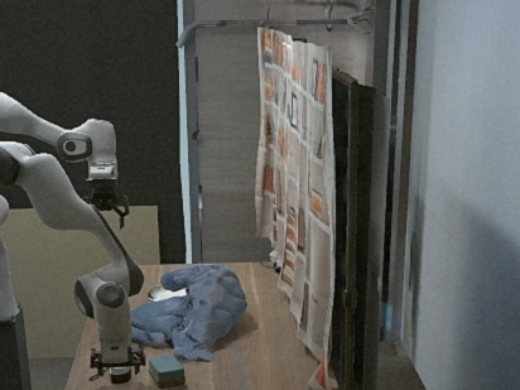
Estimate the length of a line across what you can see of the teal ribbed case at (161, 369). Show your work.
True size ~ 9.0 cm
Edges: (150, 371), (181, 366)
Size in the image = sqrt((181 - 150)**2 + (371 - 366)**2) = 31 px
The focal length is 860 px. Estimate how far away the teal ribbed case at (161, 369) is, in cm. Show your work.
Distance from the camera = focal length * true size / size in the image = 860 * 9.0 / 31 = 249.7 cm
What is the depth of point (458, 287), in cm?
364.3
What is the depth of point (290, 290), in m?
2.876
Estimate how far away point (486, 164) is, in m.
3.231
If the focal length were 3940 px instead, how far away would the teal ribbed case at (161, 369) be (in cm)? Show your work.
Distance from the camera = focal length * true size / size in the image = 3940 * 9.0 / 31 = 1143.9 cm
